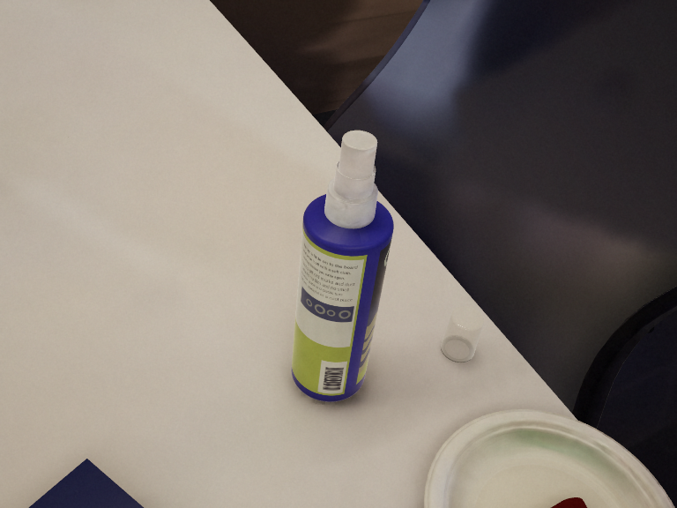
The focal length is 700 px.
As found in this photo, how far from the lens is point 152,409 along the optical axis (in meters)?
0.442

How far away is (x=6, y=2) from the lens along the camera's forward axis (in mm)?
837

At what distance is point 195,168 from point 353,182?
1.023 ft

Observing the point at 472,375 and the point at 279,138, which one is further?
the point at 279,138

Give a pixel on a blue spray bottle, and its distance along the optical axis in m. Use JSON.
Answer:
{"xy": [336, 325], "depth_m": 0.406}

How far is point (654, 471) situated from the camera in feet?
4.344

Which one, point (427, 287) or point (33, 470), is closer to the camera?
point (33, 470)

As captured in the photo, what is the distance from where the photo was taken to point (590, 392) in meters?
0.617

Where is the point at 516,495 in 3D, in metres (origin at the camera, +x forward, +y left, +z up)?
(0.421, -0.107, -0.146)

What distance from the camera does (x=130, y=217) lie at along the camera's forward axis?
575 mm

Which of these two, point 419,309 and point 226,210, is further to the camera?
point 226,210

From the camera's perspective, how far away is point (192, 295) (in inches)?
20.37

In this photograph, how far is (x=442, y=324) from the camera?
1.714ft

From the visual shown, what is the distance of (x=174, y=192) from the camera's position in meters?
0.604

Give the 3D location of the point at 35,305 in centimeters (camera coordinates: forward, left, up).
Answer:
(49.5, 21.5, -3.7)

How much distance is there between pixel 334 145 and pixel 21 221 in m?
0.290

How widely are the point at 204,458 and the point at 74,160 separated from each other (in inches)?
12.93

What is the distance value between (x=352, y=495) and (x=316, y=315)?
110 millimetres
